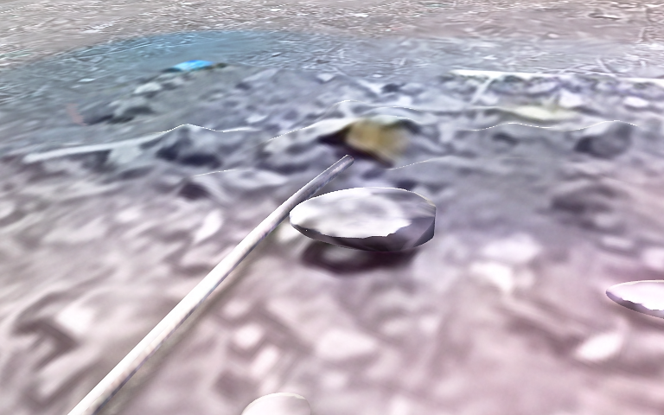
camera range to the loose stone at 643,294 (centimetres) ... 20.5
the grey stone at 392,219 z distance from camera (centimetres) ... 21.9
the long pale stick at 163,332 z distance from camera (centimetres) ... 19.5
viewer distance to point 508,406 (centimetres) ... 17.7
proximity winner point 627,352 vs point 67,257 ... point 627,352
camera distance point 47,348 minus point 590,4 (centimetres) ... -47.9
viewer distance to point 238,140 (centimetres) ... 36.3
